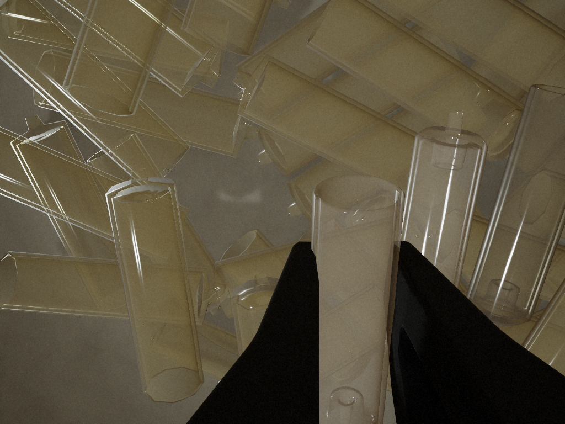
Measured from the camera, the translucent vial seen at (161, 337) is 131 mm away.
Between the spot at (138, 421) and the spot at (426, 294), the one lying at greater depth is the spot at (138, 421).
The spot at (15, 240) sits 161 mm from the camera.
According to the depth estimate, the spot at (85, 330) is 171 mm from the camera.
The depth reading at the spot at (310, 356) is 68 mm.
